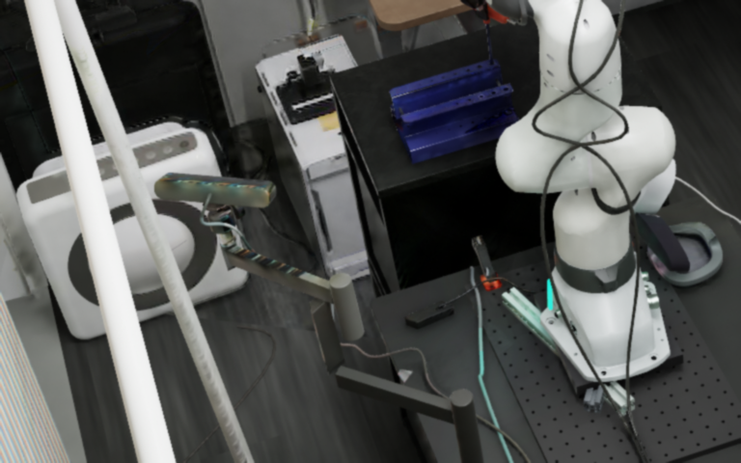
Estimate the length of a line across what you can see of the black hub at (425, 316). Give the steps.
Physical span ≈ 8.2 cm
Edge pixels: (406, 324), (453, 305)
Span in pixels = √((453 − 406)² + (324 − 305)²) = 51 px
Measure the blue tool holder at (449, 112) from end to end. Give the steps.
Physical span ≈ 20.8 cm
Edge pixels: (396, 128), (511, 93)
Span in pixels = √((511 − 396)² + (128 − 93)²) = 120 px
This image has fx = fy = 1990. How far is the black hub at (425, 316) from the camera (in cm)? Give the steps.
Depth = focal length × physical span / span in pixels = 1990 × 8.2 / 51 = 320.0 cm
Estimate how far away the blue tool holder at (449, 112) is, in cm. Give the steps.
Depth = focal length × physical span / span in pixels = 1990 × 20.8 / 120 = 344.9 cm
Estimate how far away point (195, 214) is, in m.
4.299
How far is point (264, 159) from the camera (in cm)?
481.1
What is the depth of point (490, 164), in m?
3.322
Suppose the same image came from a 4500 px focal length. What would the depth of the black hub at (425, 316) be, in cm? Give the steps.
Depth = focal length × physical span / span in pixels = 4500 × 8.2 / 51 = 723.5 cm
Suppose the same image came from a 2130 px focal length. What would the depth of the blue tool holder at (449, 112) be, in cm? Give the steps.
Depth = focal length × physical span / span in pixels = 2130 × 20.8 / 120 = 369.2 cm
